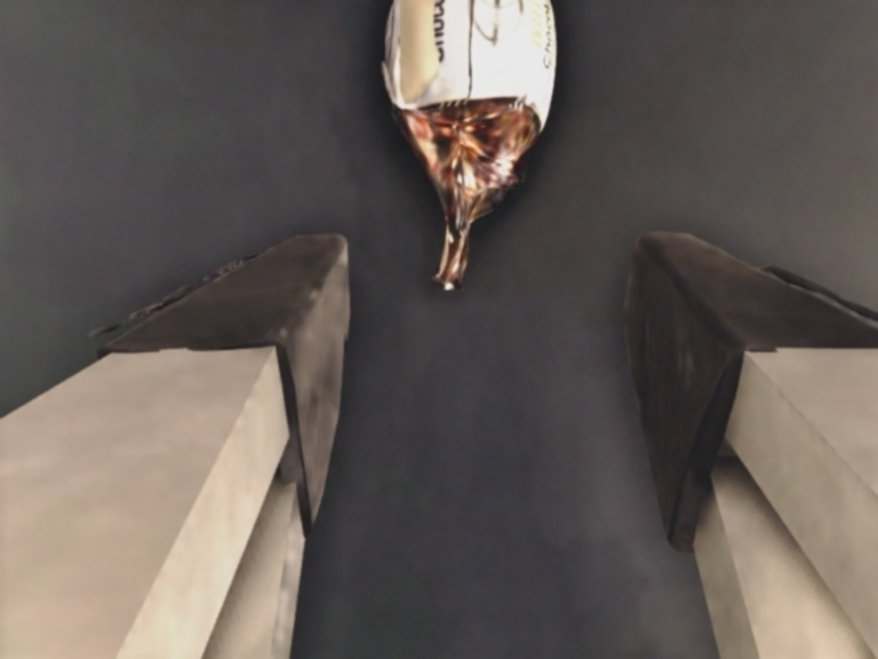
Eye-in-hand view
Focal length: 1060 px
**the candy at (464, 158) less than 3 in from the end effector fingertips
Write 1 for yes and 0 for no.**
1

**Which direction, left or right, aligns the end effector with point (255, 114)?**
left

**What advance is still needed to bring the fingertips level with point (255, 114), in inches?**
approx. 2.0 in

**side-to-side offset of point (536, 209) from fingertips
I need it in inches.**
right 0.3 in

**how far ahead along the gripper direction is point (494, 431)
I need it in inches.**
approx. 0.7 in

**I need to line up with point (494, 431). How far sideways, in inches?**
right 0.1 in

**How far does point (536, 209) lie from the point of view of this shot, in inches?**
approx. 5.4 in

